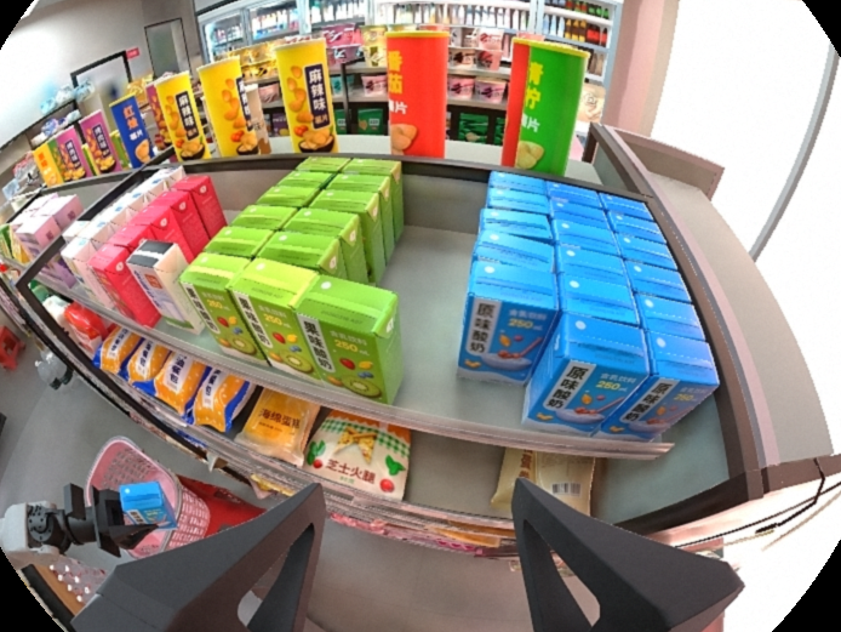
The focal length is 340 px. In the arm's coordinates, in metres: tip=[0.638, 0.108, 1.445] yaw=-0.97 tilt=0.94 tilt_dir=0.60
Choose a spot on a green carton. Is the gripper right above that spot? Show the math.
Green carton: at (339, 341)
Spot straight below the gripper: (419, 548)
Error right in the picture ≈ -0.053 m
Error up in the picture ≈ 0.109 m
Picture right, in the arm's axes = (cos(yaw), sin(yaw)) = (cos(-0.97), sin(-0.97)) = (0.565, -0.825)
Picture up, in the arm's axes = (-sin(yaw), cos(yaw)) = (0.825, 0.565)
Move = error right * picture right + error up * picture up = -0.053 * (0.565, -0.825) + 0.109 * (0.825, 0.565) = (0.060, 0.105) m
Target = tip + move = (0.638, 0.108) + (0.060, 0.105) = (0.698, 0.213) m
Distance to move = sqrt(0.060^2 + 0.105^2) = 0.121 m
Lined up (within 0.02 m)? 0.121 >= 0.02, so no
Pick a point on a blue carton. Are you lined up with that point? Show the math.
Blue carton: at (498, 347)
Spot straight below the gripper: (419, 548)
Error right in the picture ≈ 0.061 m
Error up in the picture ≈ 0.128 m
Picture right, in the arm's axes = (cos(yaw), sin(yaw)) = (cos(-0.97), sin(-0.97)) = (0.565, -0.825)
Picture up, in the arm's axes = (-sin(yaw), cos(yaw)) = (0.825, 0.565)
Move = error right * picture right + error up * picture up = 0.061 * (0.565, -0.825) + 0.128 * (0.825, 0.565) = (0.140, 0.022) m
Target = tip + move = (0.638, 0.108) + (0.140, 0.022) = (0.778, 0.130) m
Distance to move = sqrt(0.140^2 + 0.022^2) = 0.142 m
Lined up (within 0.02 m)? 0.142 >= 0.02, so no
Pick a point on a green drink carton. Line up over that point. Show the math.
Green drink carton: at (233, 329)
Spot straight below the gripper: (419, 548)
Error right in the picture ≈ -0.165 m
Error up in the picture ≈ 0.143 m
Picture right, in the arm's axes = (cos(yaw), sin(yaw)) = (cos(-0.97), sin(-0.97)) = (0.565, -0.825)
Picture up, in the arm's axes = (-sin(yaw), cos(yaw)) = (0.825, 0.565)
Move = error right * picture right + error up * picture up = -0.165 * (0.565, -0.825) + 0.143 * (0.825, 0.565) = (0.025, 0.217) m
Target = tip + move = (0.638, 0.108) + (0.025, 0.217) = (0.663, 0.325) m
Distance to move = sqrt(0.025^2 + 0.217^2) = 0.218 m
Lined up before the move (within 0.02 m)? 0.218 >= 0.02, so no
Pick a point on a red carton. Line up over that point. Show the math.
Red carton: at (178, 199)
Spot straight below the gripper: (419, 548)
Error right in the picture ≈ -0.314 m
Error up in the picture ≈ 0.313 m
Picture right, in the arm's axes = (cos(yaw), sin(yaw)) = (cos(-0.97), sin(-0.97)) = (0.565, -0.825)
Picture up, in the arm's axes = (-sin(yaw), cos(yaw)) = (0.825, 0.565)
Move = error right * picture right + error up * picture up = -0.314 * (0.565, -0.825) + 0.313 * (0.825, 0.565) = (0.081, 0.436) m
Target = tip + move = (0.638, 0.108) + (0.081, 0.436) = (0.719, 0.544) m
Distance to move = sqrt(0.081^2 + 0.436^2) = 0.443 m
Lined up before the move (within 0.02 m)? 0.443 >= 0.02, so no
